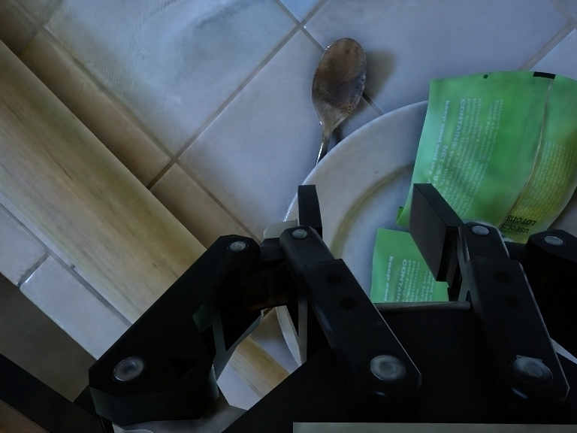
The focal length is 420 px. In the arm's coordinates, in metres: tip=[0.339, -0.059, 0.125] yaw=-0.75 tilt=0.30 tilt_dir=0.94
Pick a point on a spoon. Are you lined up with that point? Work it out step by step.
Spoon: at (348, 80)
Where the gripper would land: (346, 185)
Error right in the image: about 0.003 m
Error up in the image: about 0.060 m
Image right, in the arm's axes = (cos(yaw), sin(yaw)) = (cos(-0.75), sin(-0.75)) = (0.732, -0.682)
Image up, in the arm's axes = (-sin(yaw), cos(yaw)) = (0.682, 0.732)
Move = error right * image right + error up * image up = 0.003 * (0.732, -0.682) + 0.060 * (0.682, 0.732) = (0.043, 0.042) m
New position = tip + move = (0.339, -0.059) + (0.043, 0.042) = (0.382, -0.017) m
Distance to move = sqrt(0.043^2 + 0.042^2) = 0.060 m
Lined up (within 0.02 m)? 0.060 >= 0.02, so no
